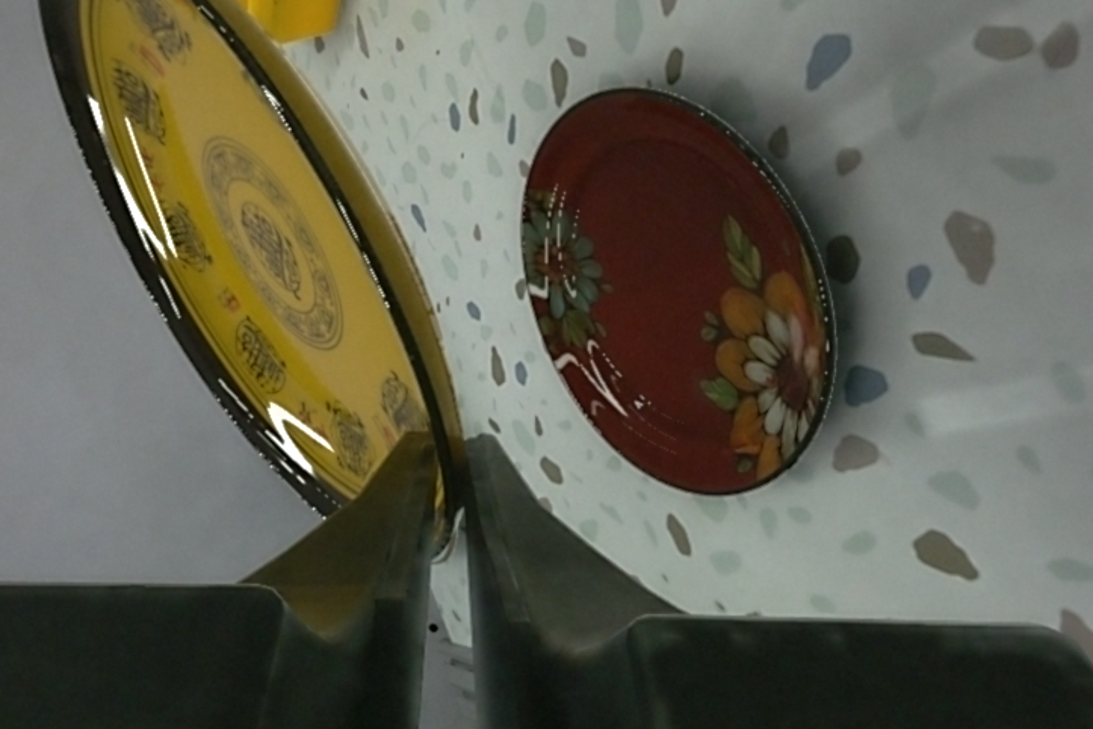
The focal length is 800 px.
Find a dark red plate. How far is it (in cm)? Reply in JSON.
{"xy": [682, 312], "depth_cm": 30.9}
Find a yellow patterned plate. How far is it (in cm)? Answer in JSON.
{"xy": [142, 91], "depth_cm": 19.5}
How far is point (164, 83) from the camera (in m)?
0.18
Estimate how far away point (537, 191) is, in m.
0.35
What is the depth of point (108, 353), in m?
0.68
